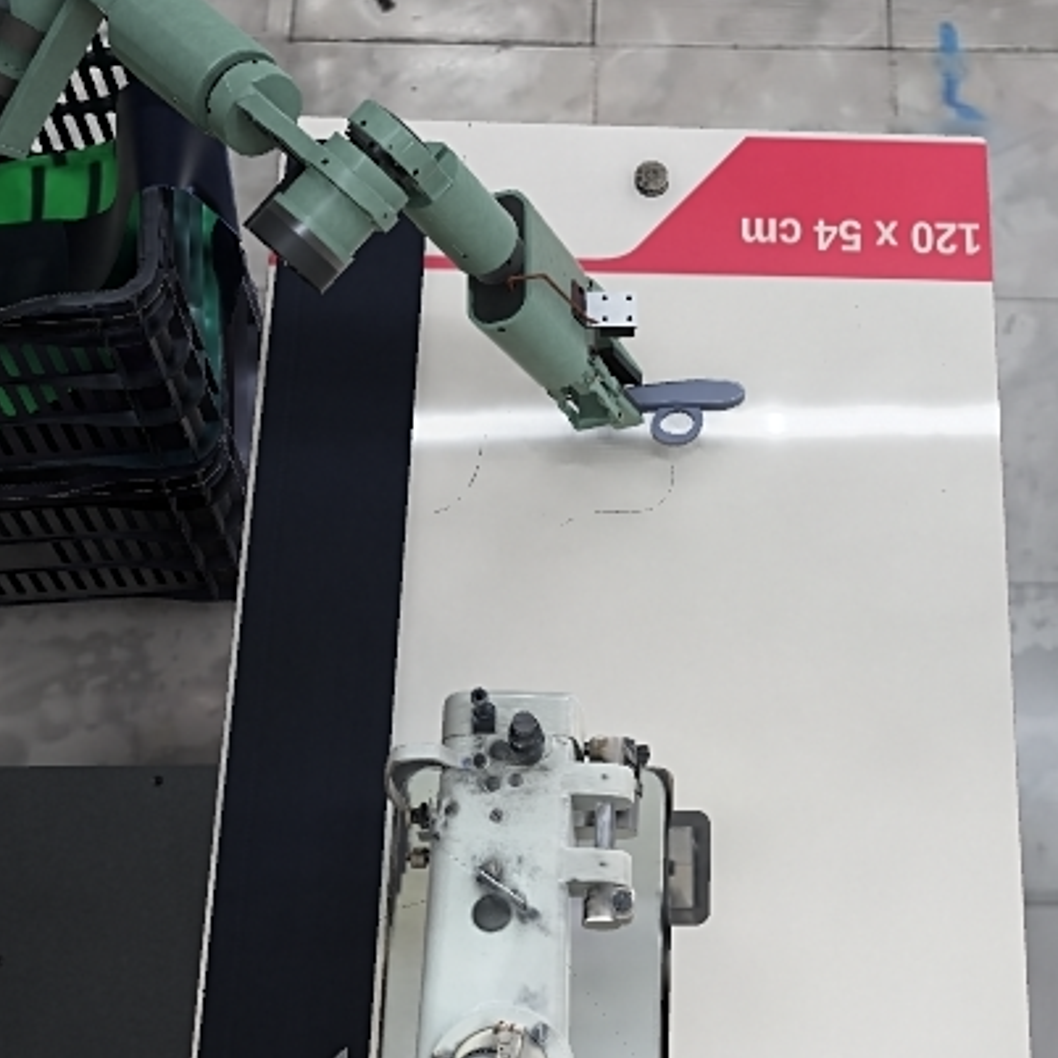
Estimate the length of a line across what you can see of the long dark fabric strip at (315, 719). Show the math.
Real size ≈ 10.7 cm
Opposite edges: (232, 714), (391, 725)
Apparent size = sqrt((391 - 232)^2 + (725 - 714)^2) = 159 px
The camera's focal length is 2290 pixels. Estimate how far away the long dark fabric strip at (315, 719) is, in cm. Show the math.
Depth = focal length * real size / apparent size = 2290 * 10.7 / 159 = 154.1 cm
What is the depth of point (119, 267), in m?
2.10
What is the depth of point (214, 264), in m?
2.19
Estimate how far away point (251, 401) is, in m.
2.43
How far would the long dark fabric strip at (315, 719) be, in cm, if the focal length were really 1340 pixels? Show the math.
Depth = focal length * real size / apparent size = 1340 * 10.7 / 159 = 90.2 cm
